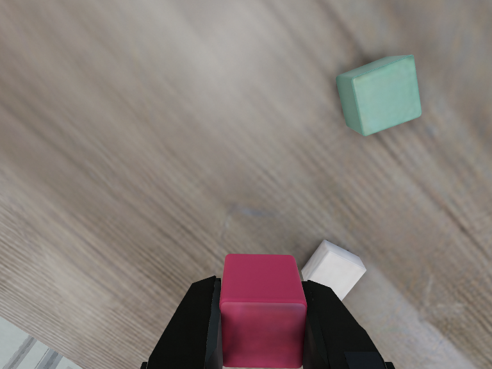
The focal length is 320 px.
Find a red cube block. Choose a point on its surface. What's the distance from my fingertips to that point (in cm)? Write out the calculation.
Where the fingertips would meet: at (260, 303), depth ≈ 12.8 cm
Red cube block: at (278, 305), depth ≈ 10.4 cm
Ahead = object depth - fingertip depth = 10.4 - 12.8 = -2.4 cm
Right of the fingertips ≈ 0.5 cm
Down from the fingertips ≈ -0.8 cm
Distance = sqrt(ahead^2 + right^2 + down^2) = sqrt((-2.4)^2 + 0.5^2 + (-0.8)^2) = 2.6 cm
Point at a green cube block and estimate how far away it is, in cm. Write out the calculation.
Position in the image: (377, 100)
Opposite edges: (342, 108), (417, 81)
Apparent span = sqrt((417 - 342)^2 + (108 - 81)^2) = 80 px
Physical span ≈ 3.9 cm
Depth = focal length * physical span / apparent span = 320 * 3.9 / 80 = 15.6 cm
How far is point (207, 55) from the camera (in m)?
0.17
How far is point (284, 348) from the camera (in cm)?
11.0
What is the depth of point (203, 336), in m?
0.09
